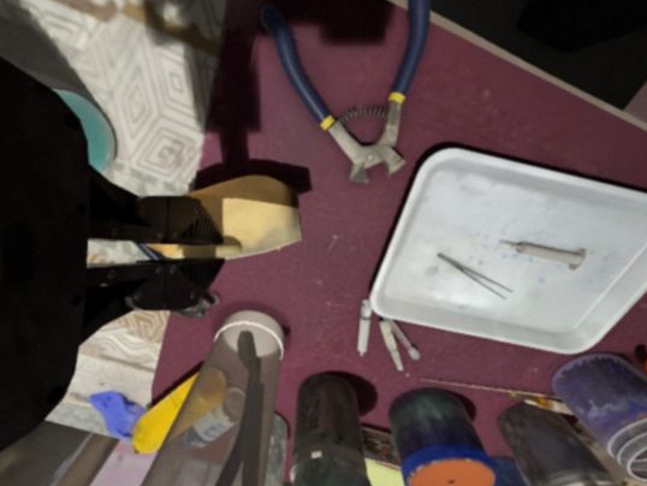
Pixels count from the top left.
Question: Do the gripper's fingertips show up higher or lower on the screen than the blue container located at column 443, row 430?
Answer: Higher

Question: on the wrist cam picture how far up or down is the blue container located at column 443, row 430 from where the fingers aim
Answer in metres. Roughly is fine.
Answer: 0.25 meters down

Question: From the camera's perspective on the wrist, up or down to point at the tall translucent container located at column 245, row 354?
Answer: Down

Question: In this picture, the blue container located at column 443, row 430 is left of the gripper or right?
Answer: Right

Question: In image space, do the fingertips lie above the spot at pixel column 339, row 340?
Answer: Yes

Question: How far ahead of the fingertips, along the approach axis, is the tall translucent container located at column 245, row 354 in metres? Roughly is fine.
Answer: Approx. 0.09 meters

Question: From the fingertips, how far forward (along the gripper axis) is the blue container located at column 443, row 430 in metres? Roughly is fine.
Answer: Approx. 0.17 meters

